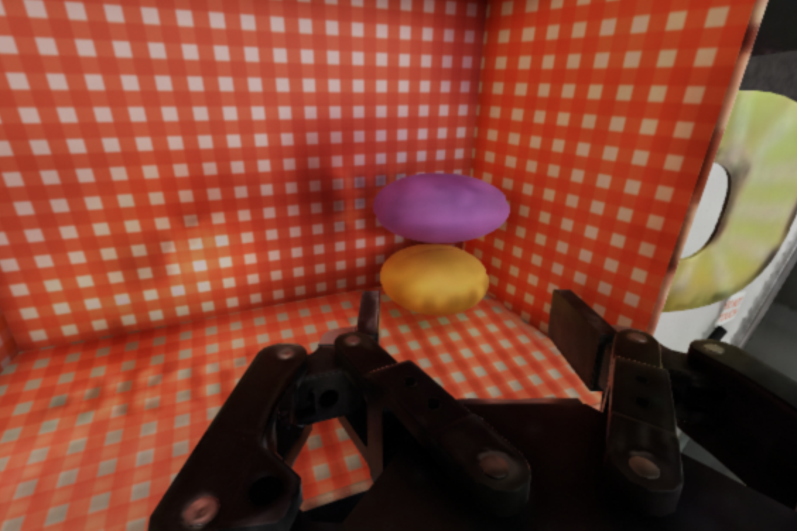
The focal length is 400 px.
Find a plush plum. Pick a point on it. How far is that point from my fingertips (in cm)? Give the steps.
Where the fingertips would meet: pixel (461, 304), depth ≈ 17.1 cm
Plush plum: pixel (469, 206), depth ≈ 16.3 cm
Forward = object depth - fingertip depth = 16.3 - 17.1 = -0.8 cm
Right of the fingertips ≈ 0.2 cm
Down from the fingertips ≈ -4.1 cm
Total distance = √(forward² + right² + down²) = √((-0.8)² + 0.2² + (-4.1)²) = 4.2 cm
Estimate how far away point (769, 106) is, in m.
0.127
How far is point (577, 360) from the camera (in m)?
0.141
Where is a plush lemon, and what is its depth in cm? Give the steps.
Location: (464, 274)
Edges: (380, 279), (488, 279)
Apparent size = 488 - 380 = 108 px
Real size ≈ 5.2 cm
Depth = focal length · real size / apparent size = 400 · 5.2 / 108 = 19.3 cm
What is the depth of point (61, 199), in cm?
15.2
